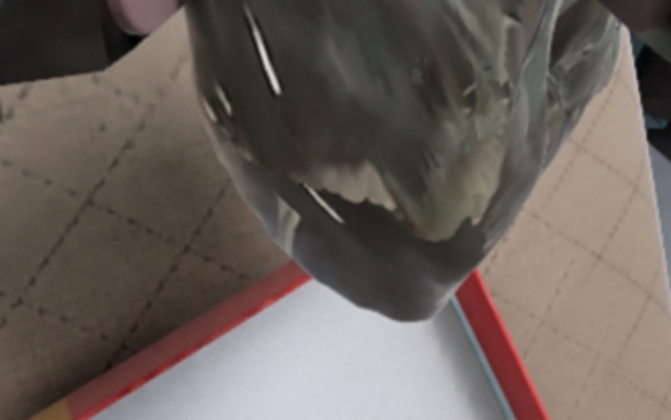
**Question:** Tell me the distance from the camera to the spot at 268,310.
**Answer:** 28.4 cm

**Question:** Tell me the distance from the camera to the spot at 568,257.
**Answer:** 33.5 cm

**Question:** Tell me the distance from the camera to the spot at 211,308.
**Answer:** 28.4 cm

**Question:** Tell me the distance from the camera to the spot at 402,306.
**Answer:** 16.7 cm

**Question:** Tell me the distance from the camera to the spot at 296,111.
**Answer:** 13.1 cm

